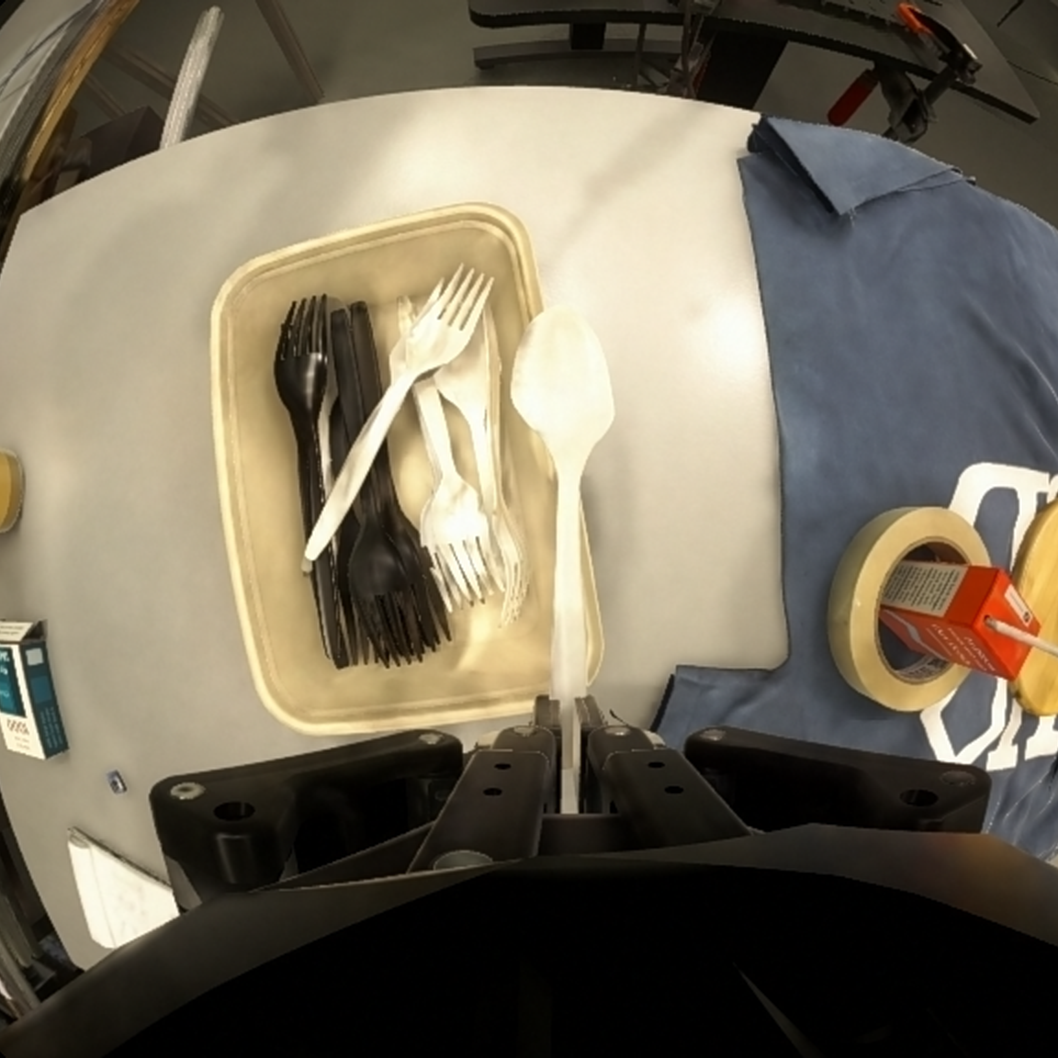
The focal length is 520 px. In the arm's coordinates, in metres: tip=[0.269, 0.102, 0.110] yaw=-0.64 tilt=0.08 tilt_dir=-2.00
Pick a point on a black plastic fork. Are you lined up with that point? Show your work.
Black plastic fork: at (408, 550)
Going straight down, the gripper lands at: (557, 665)
Error right in the image ~ -0.065 m
Error up in the image ~ 0.047 m
Image right, in the arm's axes = (cos(yaw), sin(yaw)) = (cos(-0.64), sin(-0.64)) = (0.802, -0.597)
Image up, in the arm's axes = (-sin(yaw), cos(yaw)) = (0.597, 0.802)
Move = error right * image right + error up * image up = -0.065 * (0.802, -0.597) + 0.047 * (0.597, 0.802) = (-0.024, 0.076) m
New position = tip + move = (0.269, 0.102) + (-0.024, 0.076) = (0.245, 0.178) m
Length of the move = sqrt((-0.024)**2 + 0.076**2) = 0.080 m
Lined up (within 0.02 m)? 0.080 >= 0.02, so no
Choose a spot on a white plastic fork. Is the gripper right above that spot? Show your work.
White plastic fork: at (427, 355)
Going straight down, the gripper lands at: (557, 665)
Error right in the image ~ -0.058 m
Error up in the image ~ 0.135 m
Image right, in the arm's axes = (cos(yaw), sin(yaw)) = (cos(-0.64), sin(-0.64)) = (0.802, -0.597)
Image up, in the arm's axes = (-sin(yaw), cos(yaw)) = (0.597, 0.802)
Move = error right * image right + error up * image up = -0.058 * (0.802, -0.597) + 0.135 * (0.597, 0.802) = (0.034, 0.143) m
New position = tip + move = (0.269, 0.102) + (0.034, 0.143) = (0.303, 0.245) m
Length of the move = sqrt(0.034**2 + 0.143**2) = 0.147 m
Lined up (within 0.02 m)? 0.147 >= 0.02, so no
